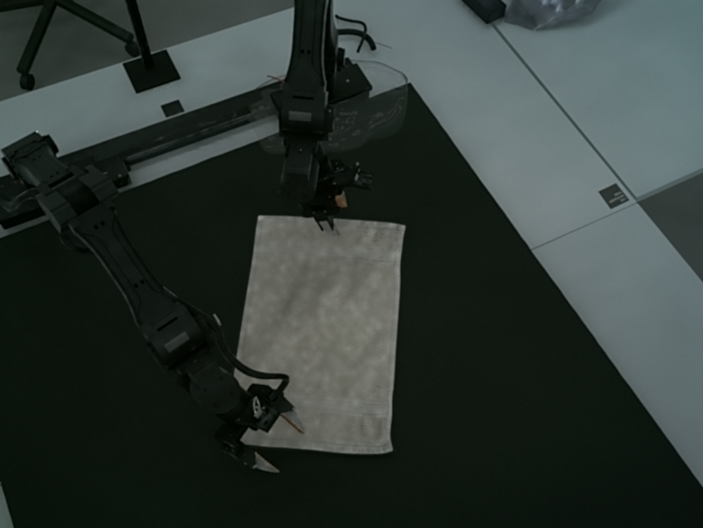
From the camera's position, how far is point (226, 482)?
118.4cm

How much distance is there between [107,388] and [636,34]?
1367 millimetres

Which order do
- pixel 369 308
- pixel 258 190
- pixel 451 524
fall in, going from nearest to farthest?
pixel 451 524 → pixel 369 308 → pixel 258 190

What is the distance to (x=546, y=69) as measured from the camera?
1653 millimetres

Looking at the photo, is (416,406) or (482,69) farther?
(482,69)

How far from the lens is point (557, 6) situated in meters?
1.698

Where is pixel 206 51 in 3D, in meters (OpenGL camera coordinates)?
(-0.318, 0.464, -1.647)

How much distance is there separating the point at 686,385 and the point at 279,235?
0.769 meters

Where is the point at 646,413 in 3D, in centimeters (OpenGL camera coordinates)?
(49.6, -25.1, -126.2)

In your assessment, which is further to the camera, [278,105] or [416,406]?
[278,105]

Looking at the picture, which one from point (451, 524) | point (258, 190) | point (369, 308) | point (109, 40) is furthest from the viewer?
point (109, 40)

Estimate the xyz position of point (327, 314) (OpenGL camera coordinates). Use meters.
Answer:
(-0.043, -0.089, -1.325)

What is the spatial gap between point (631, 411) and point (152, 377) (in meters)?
0.807

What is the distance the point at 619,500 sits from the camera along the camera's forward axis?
1190 mm

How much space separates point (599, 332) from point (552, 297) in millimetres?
102

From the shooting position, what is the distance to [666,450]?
4.042ft

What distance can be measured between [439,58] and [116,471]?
1.075 m

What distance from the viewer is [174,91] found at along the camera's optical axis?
1589mm

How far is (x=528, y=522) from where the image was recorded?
46.04 inches

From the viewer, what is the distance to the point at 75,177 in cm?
108.9

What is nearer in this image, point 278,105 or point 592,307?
point 592,307

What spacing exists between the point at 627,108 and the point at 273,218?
79.9 centimetres

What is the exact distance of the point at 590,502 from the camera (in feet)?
3.897
